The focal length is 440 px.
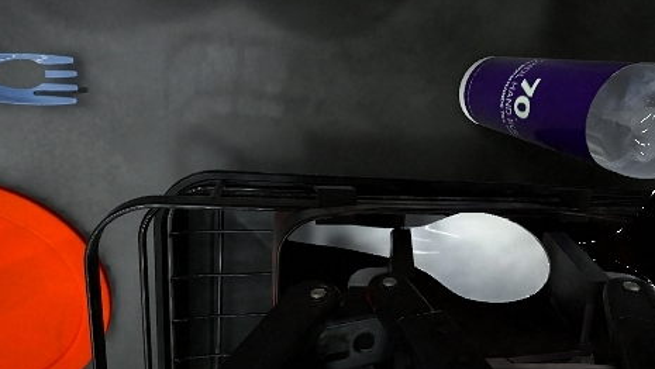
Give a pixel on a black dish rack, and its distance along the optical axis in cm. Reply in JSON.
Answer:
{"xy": [203, 202], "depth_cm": 16.9}

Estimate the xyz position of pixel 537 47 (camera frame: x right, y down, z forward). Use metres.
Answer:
(0.147, -0.096, 0.297)

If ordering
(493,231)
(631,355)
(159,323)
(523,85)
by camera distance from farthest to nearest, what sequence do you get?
(159,323) → (523,85) → (493,231) → (631,355)

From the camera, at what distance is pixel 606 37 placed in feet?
0.991

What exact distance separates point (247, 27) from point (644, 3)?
0.914 feet

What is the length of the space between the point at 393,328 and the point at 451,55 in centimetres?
23.7

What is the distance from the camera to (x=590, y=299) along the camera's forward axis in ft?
0.385

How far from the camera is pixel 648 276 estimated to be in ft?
0.544

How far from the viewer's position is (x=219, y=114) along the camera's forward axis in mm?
281

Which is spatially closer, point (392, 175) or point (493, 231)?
point (493, 231)

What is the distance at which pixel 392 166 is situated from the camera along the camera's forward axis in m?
0.307

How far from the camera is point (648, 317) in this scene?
0.094 metres

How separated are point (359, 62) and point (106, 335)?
0.249 metres

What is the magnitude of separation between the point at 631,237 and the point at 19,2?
0.317 meters

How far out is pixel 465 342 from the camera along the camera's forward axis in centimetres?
8.4

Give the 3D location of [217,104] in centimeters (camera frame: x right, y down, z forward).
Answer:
(-6.6, -4.9, 27.9)

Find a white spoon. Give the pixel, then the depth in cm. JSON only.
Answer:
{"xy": [457, 244], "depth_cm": 17.3}

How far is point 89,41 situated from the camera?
0.260 metres

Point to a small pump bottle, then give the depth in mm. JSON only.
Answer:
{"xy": [604, 103], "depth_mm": 168}

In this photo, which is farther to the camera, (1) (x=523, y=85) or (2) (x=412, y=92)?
(2) (x=412, y=92)
